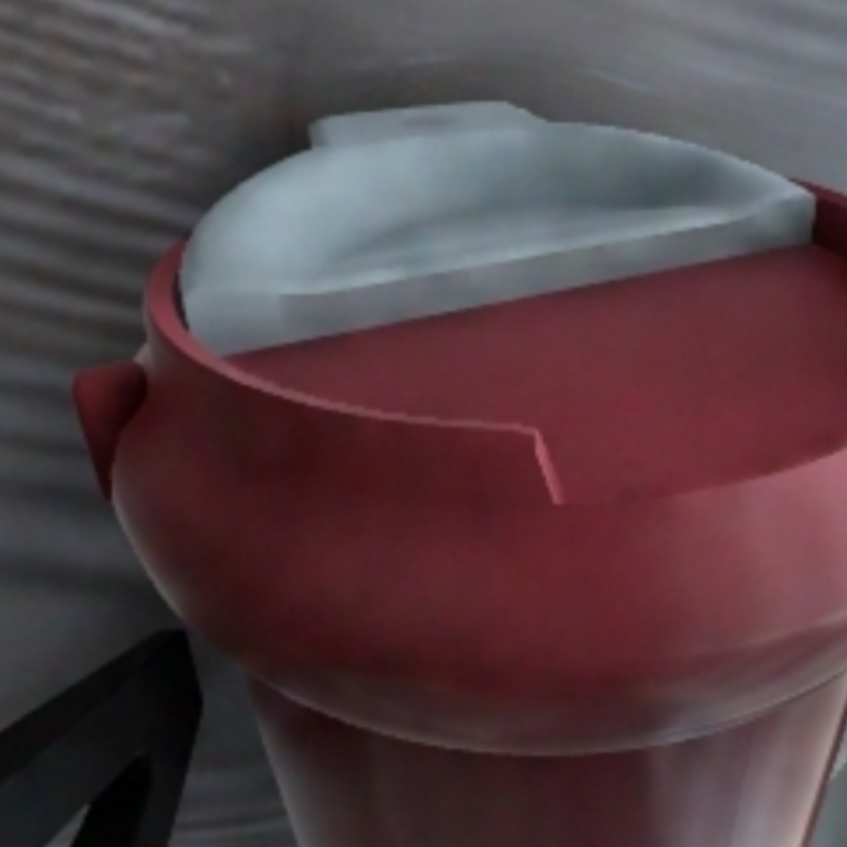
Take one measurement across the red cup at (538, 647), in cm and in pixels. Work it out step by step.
Physical span ≈ 7.4 cm
Edge pixels: (88, 454), (832, 773)
Span in pixels = sqrt((832 - 88)^2 + (773 - 454)^2) = 810 px
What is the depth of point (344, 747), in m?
0.073
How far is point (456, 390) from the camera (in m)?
0.071
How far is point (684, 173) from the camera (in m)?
0.106
